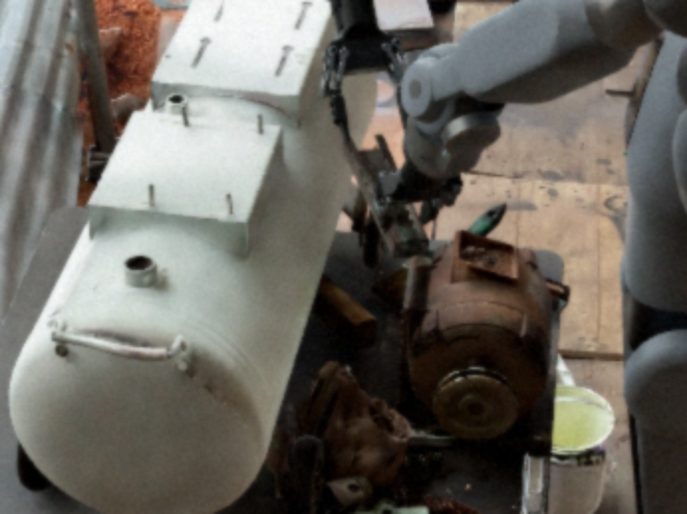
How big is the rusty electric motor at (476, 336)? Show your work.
True span ≈ 26.5 cm
Endpoints: (471, 438), (481, 236)
Span in the image = √((481 − 471)² + (438 − 236)²) = 202 px
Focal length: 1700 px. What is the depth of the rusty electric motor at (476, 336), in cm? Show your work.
Depth = focal length × true span / span in the image = 1700 × 26.5 / 202 = 223.0 cm
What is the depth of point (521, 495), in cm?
210.7
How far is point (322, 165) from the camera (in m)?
2.119
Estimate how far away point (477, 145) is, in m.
1.669
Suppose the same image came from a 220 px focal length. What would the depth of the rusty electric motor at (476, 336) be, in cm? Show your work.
Depth = focal length × true span / span in the image = 220 × 26.5 / 202 = 28.9 cm
